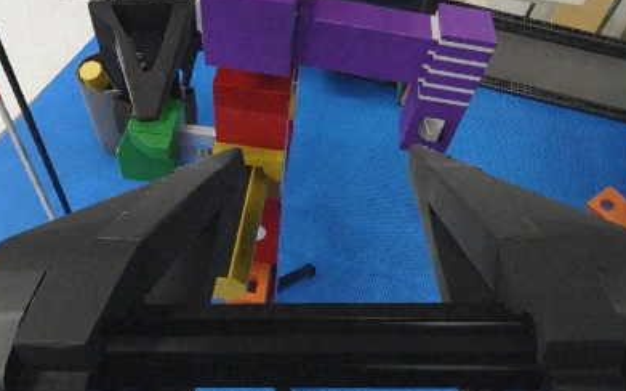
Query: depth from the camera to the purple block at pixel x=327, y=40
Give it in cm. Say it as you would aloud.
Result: eighteen centimetres
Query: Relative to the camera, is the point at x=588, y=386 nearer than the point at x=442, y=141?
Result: yes
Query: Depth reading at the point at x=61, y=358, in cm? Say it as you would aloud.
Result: eight centimetres
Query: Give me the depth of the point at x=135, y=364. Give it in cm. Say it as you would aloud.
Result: nine centimetres
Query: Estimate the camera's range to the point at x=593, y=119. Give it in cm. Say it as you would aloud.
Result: sixty-five centimetres
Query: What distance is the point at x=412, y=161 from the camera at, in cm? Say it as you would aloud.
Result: sixteen centimetres
